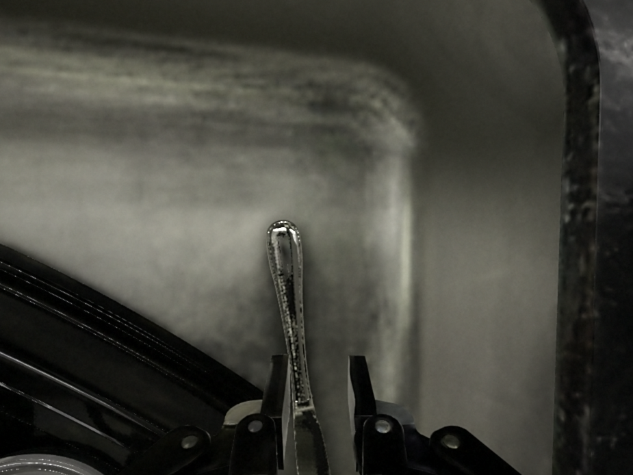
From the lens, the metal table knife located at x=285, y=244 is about 22.7 cm away.
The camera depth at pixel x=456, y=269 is 19.6 cm.
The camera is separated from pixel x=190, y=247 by 22.9 cm.
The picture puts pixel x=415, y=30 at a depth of 17.2 cm.
